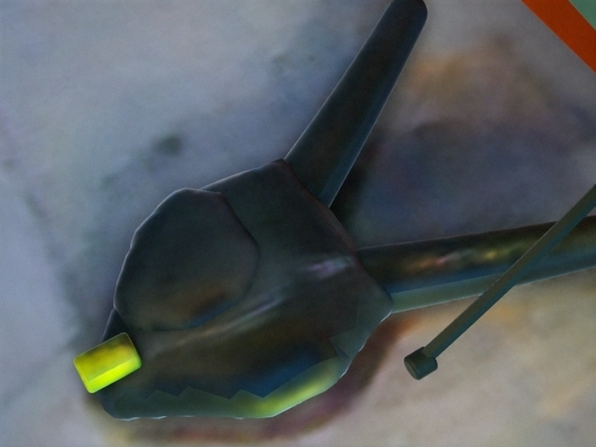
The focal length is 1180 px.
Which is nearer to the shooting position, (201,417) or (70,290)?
(201,417)

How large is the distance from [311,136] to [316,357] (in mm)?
74

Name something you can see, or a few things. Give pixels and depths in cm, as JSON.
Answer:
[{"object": "spring clamp", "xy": [202, 273], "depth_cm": 31.5}]

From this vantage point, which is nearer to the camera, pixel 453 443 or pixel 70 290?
pixel 453 443

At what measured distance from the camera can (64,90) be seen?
0.40 meters

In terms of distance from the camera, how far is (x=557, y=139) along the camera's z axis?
372mm

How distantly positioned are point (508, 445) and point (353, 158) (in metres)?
0.10

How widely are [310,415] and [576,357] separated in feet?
0.25

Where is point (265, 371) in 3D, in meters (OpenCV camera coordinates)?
(-0.009, 0.038, 0.307)

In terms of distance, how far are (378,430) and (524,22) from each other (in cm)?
15.5

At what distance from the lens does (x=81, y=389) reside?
0.34 m

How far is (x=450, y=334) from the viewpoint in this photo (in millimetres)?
239

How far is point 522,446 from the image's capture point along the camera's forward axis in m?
0.32

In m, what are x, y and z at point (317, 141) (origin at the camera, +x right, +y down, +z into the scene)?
(0.006, -0.024, 0.350)

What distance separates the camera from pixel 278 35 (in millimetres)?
403

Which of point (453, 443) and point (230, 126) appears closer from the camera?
point (453, 443)

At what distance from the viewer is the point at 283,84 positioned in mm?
392

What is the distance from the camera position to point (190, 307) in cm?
31.1
